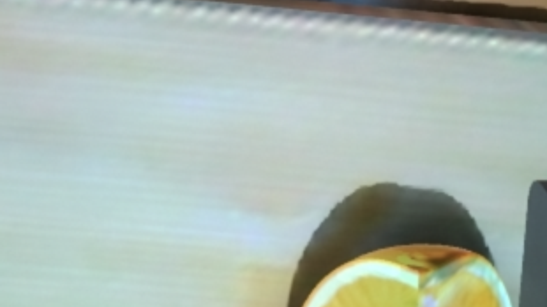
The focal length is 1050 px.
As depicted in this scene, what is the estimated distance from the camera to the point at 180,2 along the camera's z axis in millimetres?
279

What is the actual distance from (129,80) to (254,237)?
58 millimetres

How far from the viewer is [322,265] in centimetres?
30.5

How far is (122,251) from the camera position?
0.991 feet

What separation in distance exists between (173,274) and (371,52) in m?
0.086

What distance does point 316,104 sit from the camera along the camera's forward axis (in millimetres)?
289

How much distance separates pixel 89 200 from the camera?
297mm

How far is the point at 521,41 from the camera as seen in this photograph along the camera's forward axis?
28.4 cm

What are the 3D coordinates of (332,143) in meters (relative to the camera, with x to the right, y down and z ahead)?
(0.016, -0.003, 0.293)

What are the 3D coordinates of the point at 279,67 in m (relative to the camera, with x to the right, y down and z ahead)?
(0.002, -0.023, 0.285)

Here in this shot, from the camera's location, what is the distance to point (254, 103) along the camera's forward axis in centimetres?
28.9

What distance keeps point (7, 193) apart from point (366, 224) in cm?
10.2

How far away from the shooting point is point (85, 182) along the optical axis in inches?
11.62

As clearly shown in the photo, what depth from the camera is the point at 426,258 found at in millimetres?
271

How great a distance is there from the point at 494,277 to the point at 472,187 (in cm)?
2.7

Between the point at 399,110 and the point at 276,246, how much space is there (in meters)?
0.053

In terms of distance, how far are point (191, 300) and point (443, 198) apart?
79 mm

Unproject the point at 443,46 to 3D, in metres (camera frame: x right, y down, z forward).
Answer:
(0.046, -0.029, 0.284)
